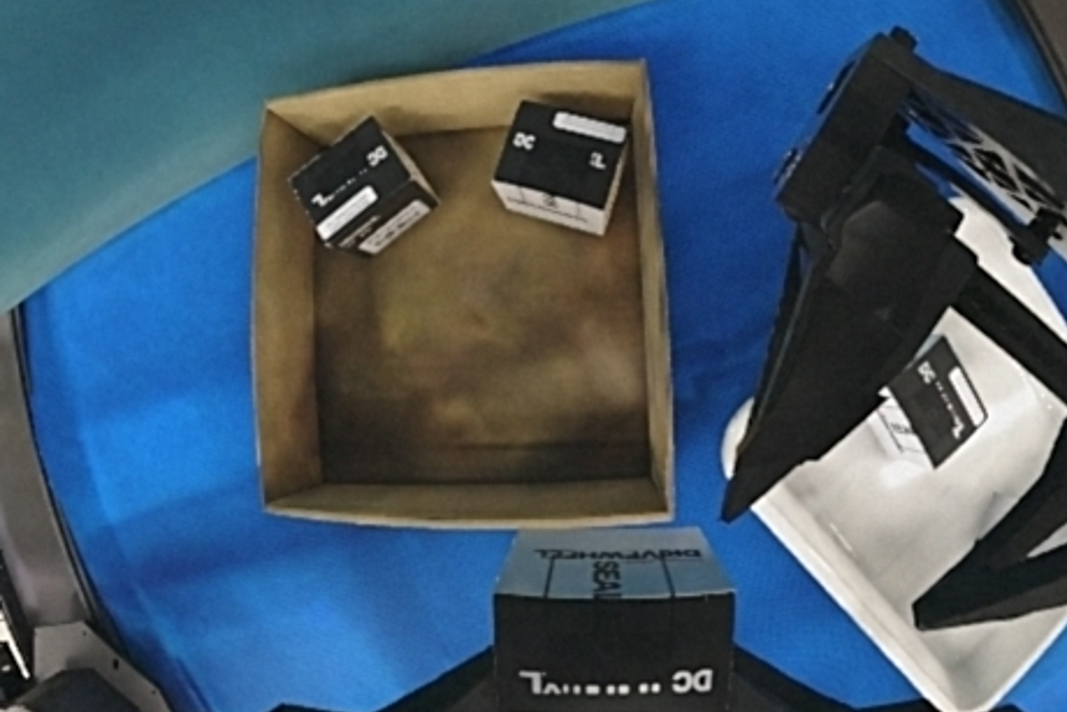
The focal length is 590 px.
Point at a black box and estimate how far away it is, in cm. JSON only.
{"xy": [569, 165], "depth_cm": 28.2}
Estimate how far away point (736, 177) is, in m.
0.34
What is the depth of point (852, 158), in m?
0.09
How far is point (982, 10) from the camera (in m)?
0.35
